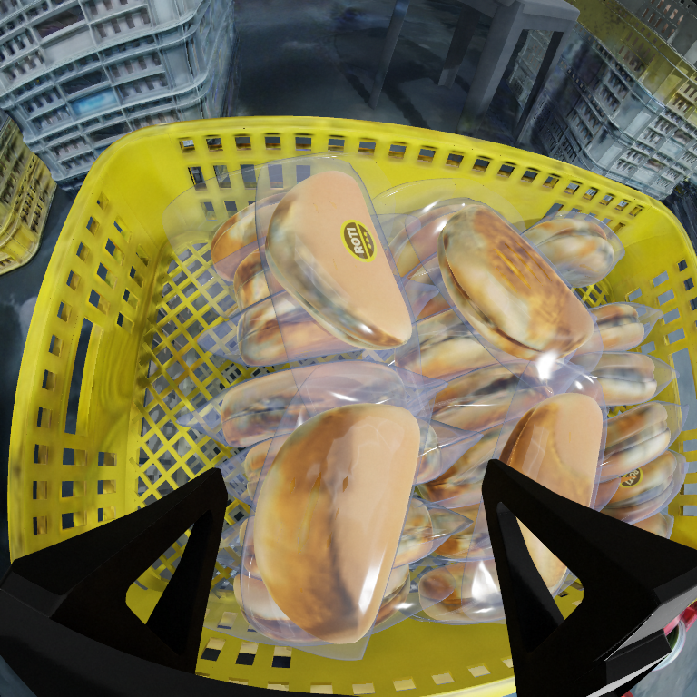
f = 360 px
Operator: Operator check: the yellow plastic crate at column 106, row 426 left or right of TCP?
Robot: Should be left.
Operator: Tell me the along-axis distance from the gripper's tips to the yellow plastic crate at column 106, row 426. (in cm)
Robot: 12.1 cm.
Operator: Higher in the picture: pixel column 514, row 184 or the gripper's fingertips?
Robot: Pixel column 514, row 184 is higher in the picture.
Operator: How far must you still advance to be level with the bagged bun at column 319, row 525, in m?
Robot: 0.033 m in the pointing direction.
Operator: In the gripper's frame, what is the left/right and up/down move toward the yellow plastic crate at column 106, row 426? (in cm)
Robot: Move the gripper 21.4 cm to the left and 7.8 cm down.
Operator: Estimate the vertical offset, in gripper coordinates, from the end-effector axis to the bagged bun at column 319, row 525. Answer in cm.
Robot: Go 6.3 cm down.
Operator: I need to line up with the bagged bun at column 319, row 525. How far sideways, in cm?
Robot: Looks like 1.7 cm to the left.
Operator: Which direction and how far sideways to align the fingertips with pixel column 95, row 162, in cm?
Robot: Maybe 21.8 cm to the left.
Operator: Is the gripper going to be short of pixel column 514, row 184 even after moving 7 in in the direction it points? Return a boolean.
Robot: True
